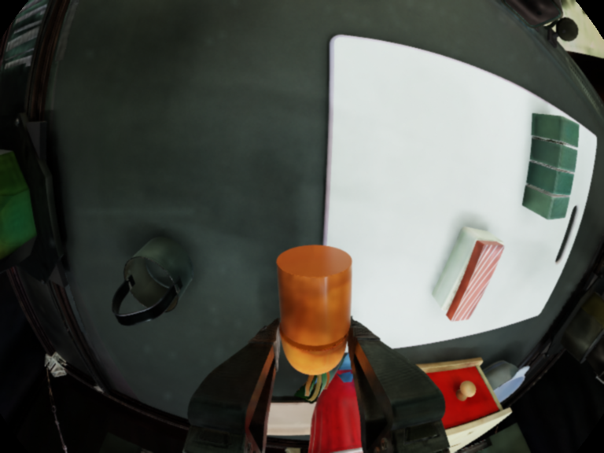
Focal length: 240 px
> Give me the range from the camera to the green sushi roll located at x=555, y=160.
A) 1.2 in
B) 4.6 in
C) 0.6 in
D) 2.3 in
B
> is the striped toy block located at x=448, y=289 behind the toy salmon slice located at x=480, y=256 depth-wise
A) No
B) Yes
B
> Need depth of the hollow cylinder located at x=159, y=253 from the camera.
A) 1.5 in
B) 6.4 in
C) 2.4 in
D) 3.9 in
B
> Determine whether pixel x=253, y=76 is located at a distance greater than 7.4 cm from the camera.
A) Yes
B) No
A
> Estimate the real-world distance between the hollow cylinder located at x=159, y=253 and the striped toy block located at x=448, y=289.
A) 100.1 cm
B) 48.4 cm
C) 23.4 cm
C
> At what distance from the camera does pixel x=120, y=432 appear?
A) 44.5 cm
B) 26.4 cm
B
